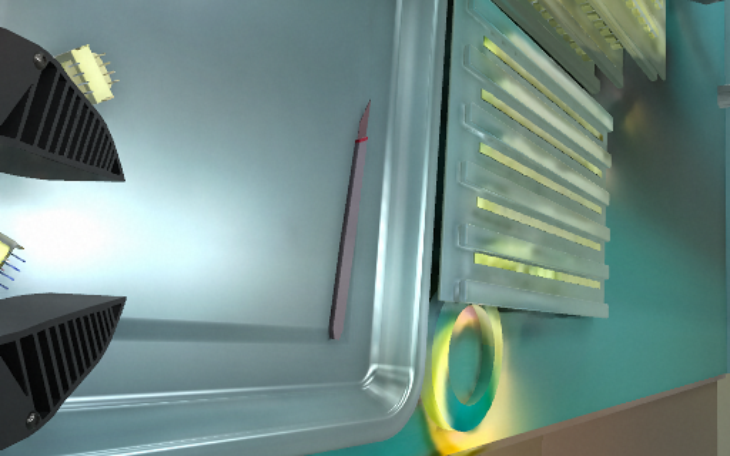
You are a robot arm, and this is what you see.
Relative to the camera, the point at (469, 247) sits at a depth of 15.4 in.
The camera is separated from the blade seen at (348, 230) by 12.6 in.
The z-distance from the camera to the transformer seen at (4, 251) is 7.1 in.
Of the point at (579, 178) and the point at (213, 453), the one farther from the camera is the point at (579, 178).
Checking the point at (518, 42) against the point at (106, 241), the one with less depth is the point at (106, 241).
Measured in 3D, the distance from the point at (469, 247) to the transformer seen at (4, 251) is 10.6 in.
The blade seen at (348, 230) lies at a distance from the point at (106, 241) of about 5.2 in.
